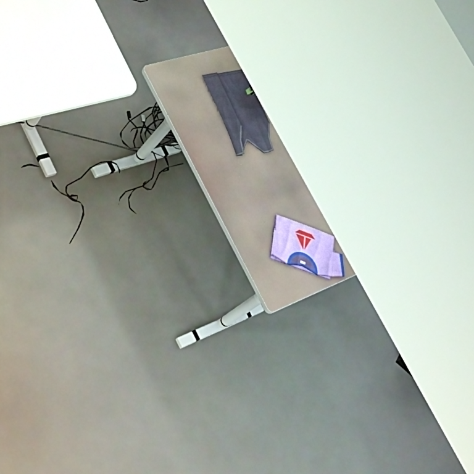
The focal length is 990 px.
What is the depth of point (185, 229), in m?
5.15
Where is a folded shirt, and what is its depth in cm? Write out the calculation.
Location: (249, 110)
Opposite edges: (224, 72), (256, 148)
Apparent span = √((256 − 224)² + (148 − 72)²) = 82 px
Physical span ≈ 39.1 cm
Distance = focal length × physical span / apparent span = 990 × 39.1 / 82 = 472.1 cm
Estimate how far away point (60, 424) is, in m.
4.42
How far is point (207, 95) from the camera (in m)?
4.43
